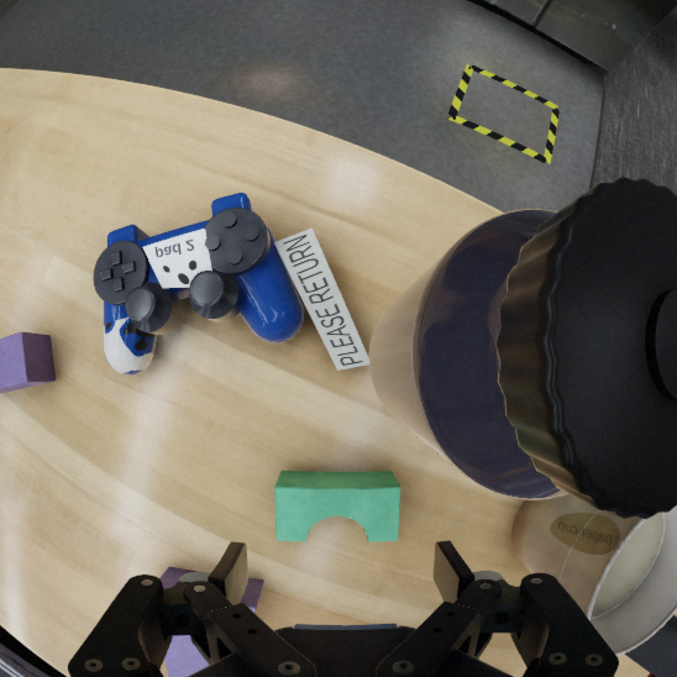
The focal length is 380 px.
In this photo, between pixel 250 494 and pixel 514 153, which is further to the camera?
pixel 514 153

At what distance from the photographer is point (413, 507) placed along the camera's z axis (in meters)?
0.245

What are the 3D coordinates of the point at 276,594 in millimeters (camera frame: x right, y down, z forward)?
(-46, 190, 238)

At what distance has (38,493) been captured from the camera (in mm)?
236

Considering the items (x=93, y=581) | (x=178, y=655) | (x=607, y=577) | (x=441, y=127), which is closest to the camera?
(x=607, y=577)

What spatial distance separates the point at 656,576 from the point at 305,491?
0.245 meters

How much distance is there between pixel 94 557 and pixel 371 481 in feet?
0.786

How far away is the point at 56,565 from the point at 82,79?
0.462m

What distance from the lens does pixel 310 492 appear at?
0.208 meters

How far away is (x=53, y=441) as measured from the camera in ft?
0.787

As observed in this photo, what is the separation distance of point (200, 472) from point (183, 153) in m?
0.238

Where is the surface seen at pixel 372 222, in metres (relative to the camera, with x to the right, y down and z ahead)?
(0.024, -0.080, 0.256)

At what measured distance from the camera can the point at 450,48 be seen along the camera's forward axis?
4.412 ft

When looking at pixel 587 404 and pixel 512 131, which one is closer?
pixel 587 404

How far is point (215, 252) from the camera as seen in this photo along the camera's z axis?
20.8cm

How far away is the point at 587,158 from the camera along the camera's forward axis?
1.340m

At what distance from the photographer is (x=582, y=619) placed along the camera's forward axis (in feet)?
0.244
